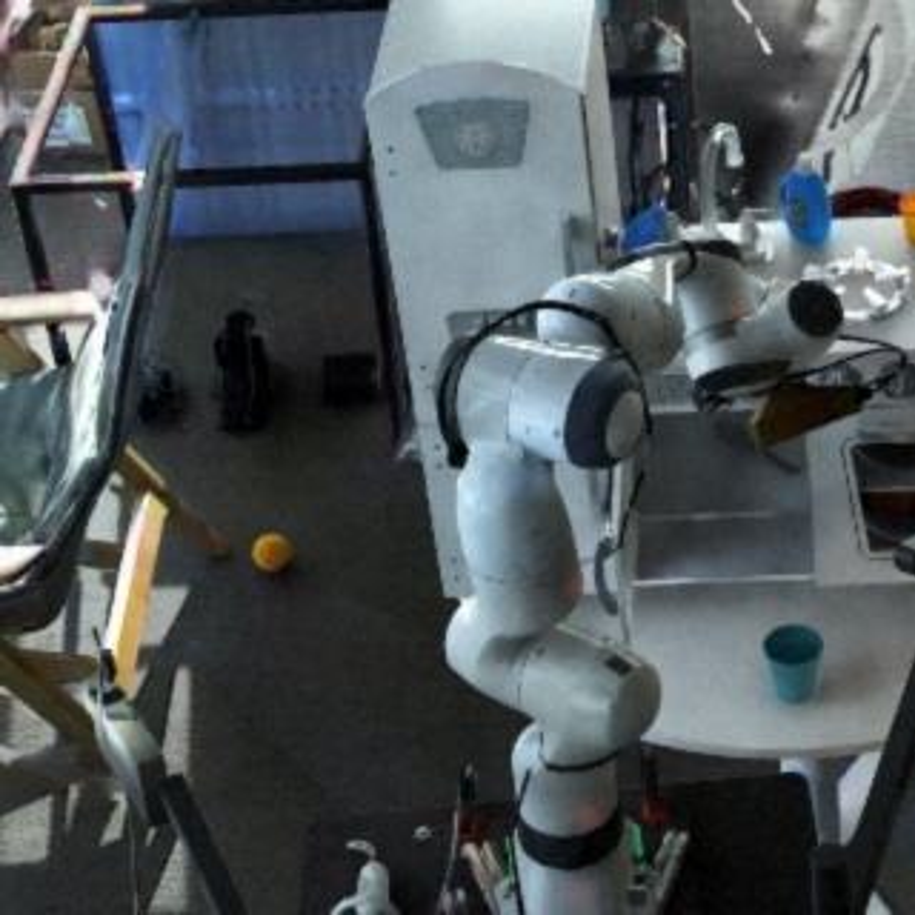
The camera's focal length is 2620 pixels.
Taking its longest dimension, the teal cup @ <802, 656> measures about 0.10 metres.
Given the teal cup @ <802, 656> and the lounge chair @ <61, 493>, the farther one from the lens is the lounge chair.
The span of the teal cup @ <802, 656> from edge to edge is 0.07 metres.
